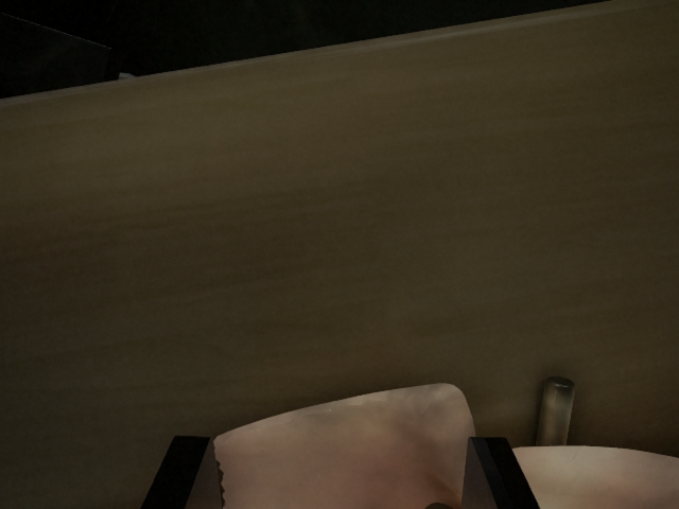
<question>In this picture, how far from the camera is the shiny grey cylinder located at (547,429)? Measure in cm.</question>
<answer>Maybe 15.4 cm.</answer>
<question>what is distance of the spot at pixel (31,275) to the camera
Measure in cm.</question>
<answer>The depth is 14.2 cm.</answer>
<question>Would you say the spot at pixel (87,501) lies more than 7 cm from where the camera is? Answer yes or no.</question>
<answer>Yes.</answer>
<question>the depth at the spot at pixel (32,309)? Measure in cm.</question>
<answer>About 14.4 cm from the camera.</answer>
